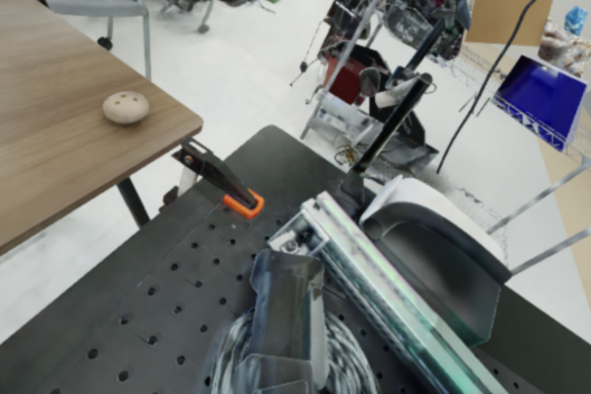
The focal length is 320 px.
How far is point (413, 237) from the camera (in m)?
0.348
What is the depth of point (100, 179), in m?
0.379
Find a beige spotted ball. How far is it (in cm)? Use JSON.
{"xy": [129, 108], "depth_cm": 42.6}
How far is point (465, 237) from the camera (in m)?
0.365
